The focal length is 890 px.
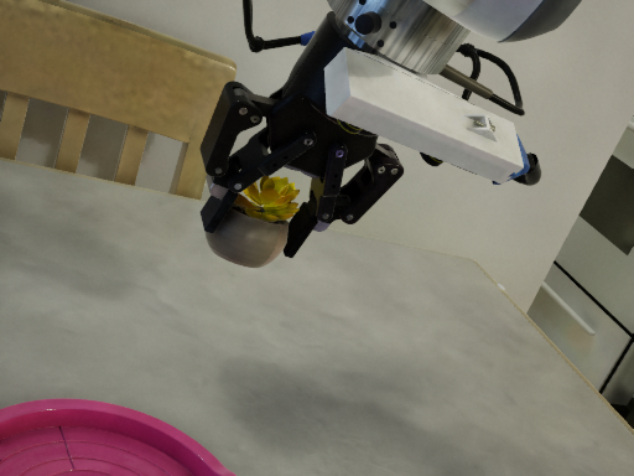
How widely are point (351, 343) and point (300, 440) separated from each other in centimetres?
17.2

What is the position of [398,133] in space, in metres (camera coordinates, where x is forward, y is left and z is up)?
(0.493, -0.045, 0.058)

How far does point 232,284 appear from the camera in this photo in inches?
31.75

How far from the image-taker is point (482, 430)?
0.74m

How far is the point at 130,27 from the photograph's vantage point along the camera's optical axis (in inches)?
36.14

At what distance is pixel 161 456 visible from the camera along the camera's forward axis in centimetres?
55.4

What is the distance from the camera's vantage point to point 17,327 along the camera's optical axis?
24.55 inches

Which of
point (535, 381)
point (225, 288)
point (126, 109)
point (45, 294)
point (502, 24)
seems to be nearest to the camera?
point (502, 24)

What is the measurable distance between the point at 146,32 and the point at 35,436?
518 millimetres

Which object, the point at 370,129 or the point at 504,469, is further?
the point at 504,469

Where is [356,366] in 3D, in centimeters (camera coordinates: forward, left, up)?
(75.9, -3.3, -11.0)

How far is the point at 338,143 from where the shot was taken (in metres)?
0.59

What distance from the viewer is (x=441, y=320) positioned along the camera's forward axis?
91.2 centimetres

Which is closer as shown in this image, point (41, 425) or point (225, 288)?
point (41, 425)

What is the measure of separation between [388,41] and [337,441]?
11.60 inches

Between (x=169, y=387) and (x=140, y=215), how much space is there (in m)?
0.28

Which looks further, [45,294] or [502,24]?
[45,294]

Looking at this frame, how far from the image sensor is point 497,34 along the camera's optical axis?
441mm

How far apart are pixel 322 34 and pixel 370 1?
4.6 cm

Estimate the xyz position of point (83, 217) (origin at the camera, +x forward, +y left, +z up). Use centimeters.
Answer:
(81.3, 21.4, 1.9)

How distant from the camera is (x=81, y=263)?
737 millimetres

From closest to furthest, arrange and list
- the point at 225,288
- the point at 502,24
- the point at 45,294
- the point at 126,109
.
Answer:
the point at 502,24 < the point at 45,294 < the point at 225,288 < the point at 126,109

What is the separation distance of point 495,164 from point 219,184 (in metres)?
0.19
